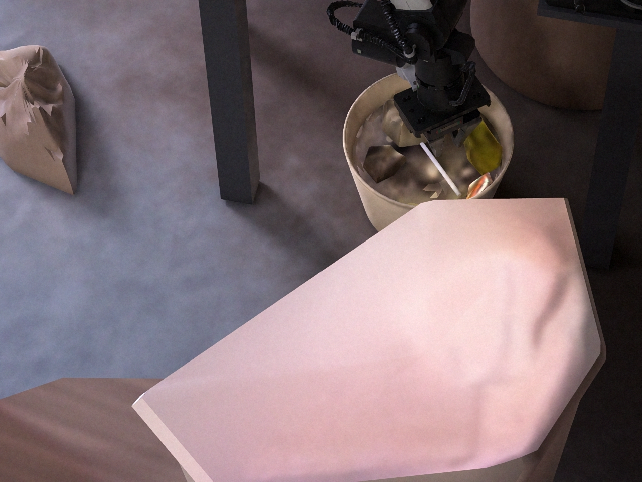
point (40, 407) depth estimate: 2.10 meters
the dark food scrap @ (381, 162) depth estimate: 2.42 meters
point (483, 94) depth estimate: 2.34 meters
